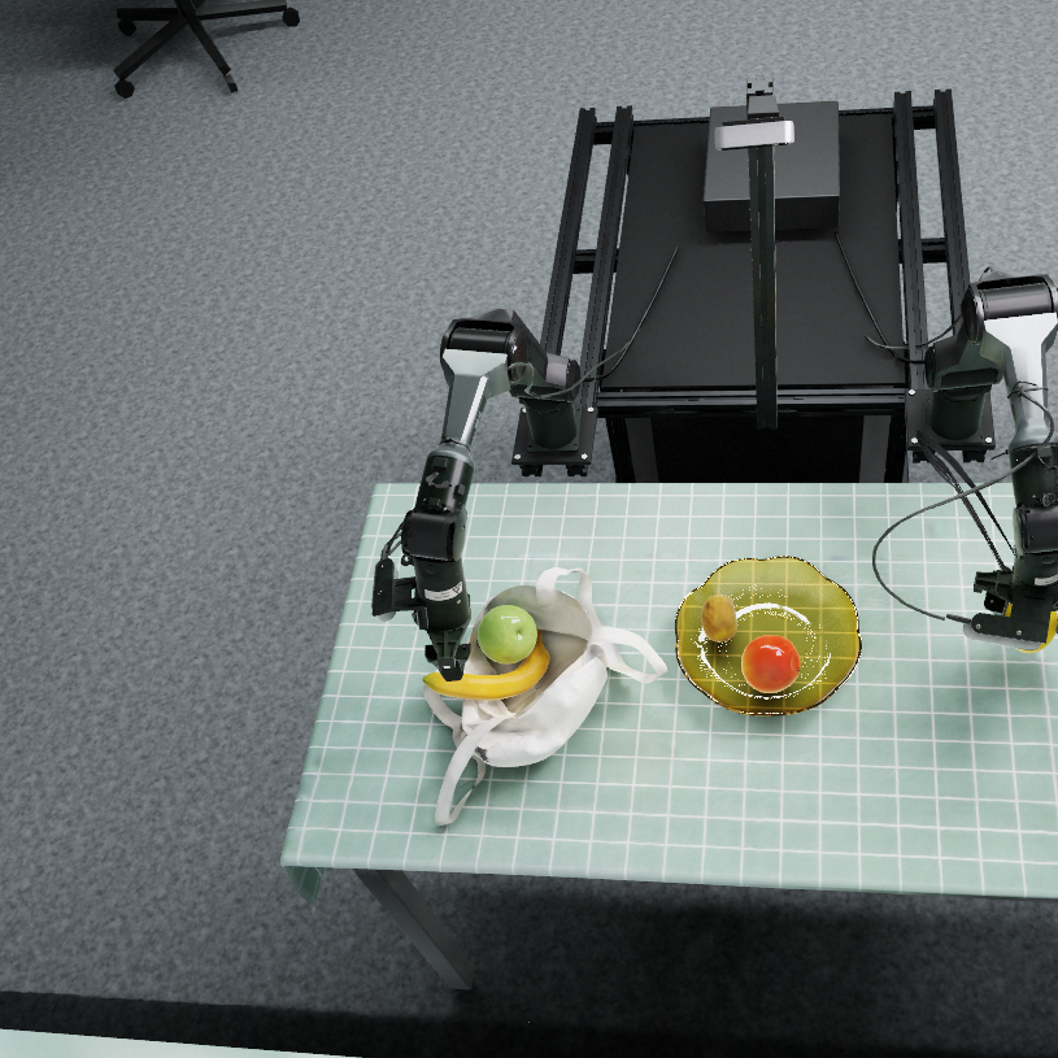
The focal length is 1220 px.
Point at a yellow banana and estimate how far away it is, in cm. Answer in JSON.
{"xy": [471, 689], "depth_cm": 160.1}
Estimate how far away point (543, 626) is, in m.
1.682
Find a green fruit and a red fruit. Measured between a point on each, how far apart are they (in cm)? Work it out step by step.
Green fruit: pixel (514, 644), depth ≈ 161.6 cm
Red fruit: pixel (780, 667), depth ≈ 155.0 cm
Offset across the image ≈ 34.3 cm
Depth offset = 161.6 - 155.0 = 6.6 cm
Straight-line distance = √(offset across the image² + depth offset²) = √(34.3² + 6.6²) = 34.9 cm
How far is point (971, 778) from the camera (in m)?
1.509
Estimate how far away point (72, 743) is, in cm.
259.8
